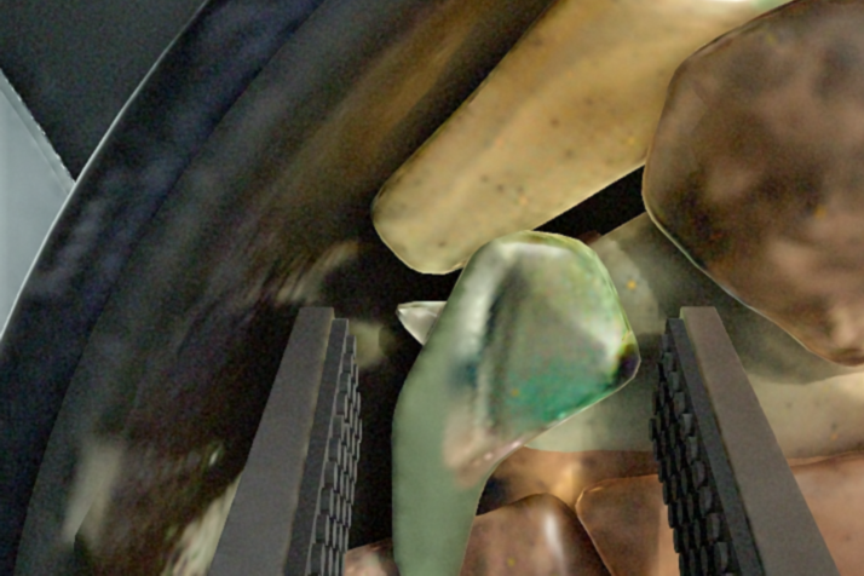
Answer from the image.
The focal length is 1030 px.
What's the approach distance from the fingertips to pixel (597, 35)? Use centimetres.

0.9 cm

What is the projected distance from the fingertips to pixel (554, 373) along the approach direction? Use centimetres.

0.6 cm

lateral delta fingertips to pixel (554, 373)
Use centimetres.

0.7 cm right

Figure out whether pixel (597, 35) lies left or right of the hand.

right

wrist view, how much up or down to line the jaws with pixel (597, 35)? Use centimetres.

4.5 cm up

